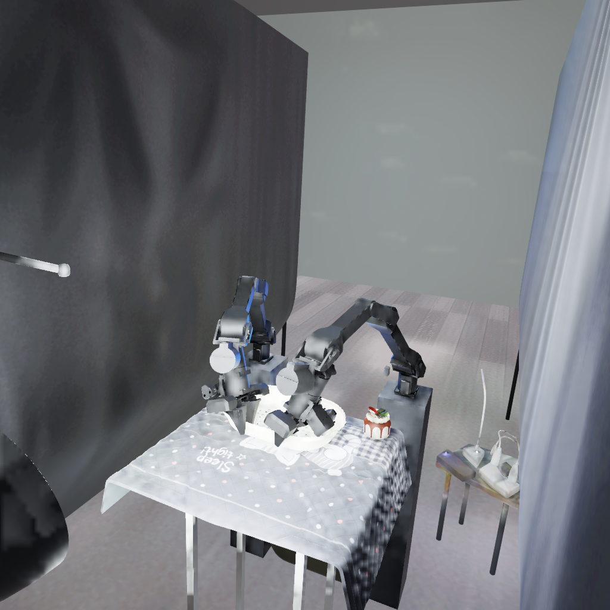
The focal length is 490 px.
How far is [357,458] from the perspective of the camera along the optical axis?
3.740 ft

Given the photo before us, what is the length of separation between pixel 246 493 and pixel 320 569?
2.890 feet

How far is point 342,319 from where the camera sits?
3.720 feet

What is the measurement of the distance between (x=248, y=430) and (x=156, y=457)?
21.2cm

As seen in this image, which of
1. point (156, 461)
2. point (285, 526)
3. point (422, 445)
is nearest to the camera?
point (285, 526)

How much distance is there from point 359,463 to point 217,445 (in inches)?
13.19

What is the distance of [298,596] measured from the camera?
3.505 ft

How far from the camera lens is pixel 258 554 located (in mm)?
1814

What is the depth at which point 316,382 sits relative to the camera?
1058mm

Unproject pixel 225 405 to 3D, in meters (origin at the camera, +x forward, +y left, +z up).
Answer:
(1.081, 0.174, -0.221)

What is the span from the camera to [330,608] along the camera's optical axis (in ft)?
4.457

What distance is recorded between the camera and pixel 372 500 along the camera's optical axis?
3.327ft

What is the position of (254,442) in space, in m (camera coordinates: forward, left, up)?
(1.182, 0.122, -0.331)

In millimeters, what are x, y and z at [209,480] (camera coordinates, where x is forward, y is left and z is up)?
(1039, 200, -370)

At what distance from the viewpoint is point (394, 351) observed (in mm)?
1395

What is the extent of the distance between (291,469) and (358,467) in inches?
6.04

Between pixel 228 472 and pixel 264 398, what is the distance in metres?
0.309

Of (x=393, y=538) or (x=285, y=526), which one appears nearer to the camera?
(x=285, y=526)

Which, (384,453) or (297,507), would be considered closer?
(297,507)

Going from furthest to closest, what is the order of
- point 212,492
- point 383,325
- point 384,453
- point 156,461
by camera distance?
point 383,325 → point 384,453 → point 156,461 → point 212,492

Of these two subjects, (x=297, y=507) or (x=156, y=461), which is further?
(x=156, y=461)

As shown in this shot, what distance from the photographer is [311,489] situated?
102.3 cm
